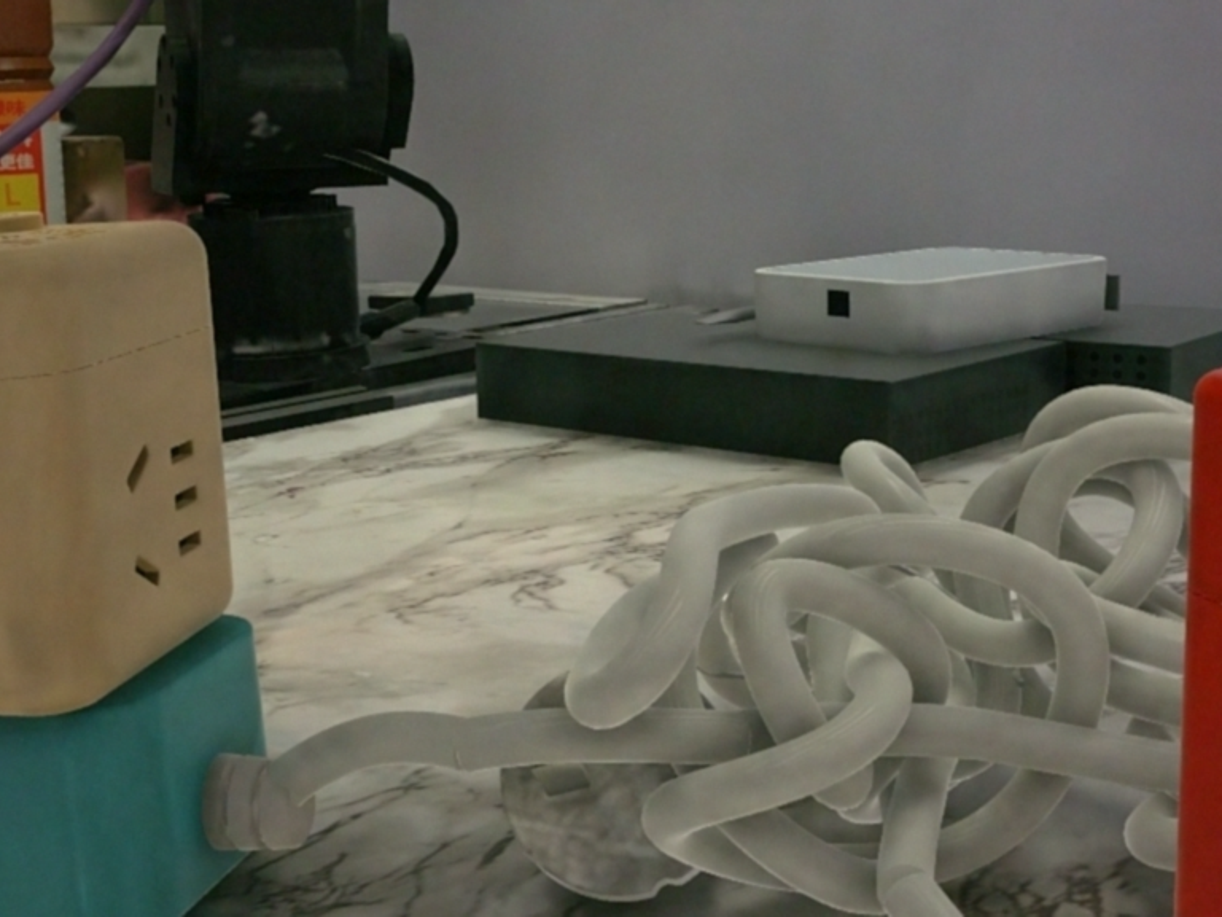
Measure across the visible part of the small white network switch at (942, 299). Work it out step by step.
Physical size: about 12.4 cm
Endpoints: (756, 316), (1119, 283)
Size in pixels = sqrt((1119 - 756)^2 + (316 - 283)^2) = 364 px
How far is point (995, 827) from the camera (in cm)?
28.4
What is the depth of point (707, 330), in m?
0.69
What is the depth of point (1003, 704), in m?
0.32
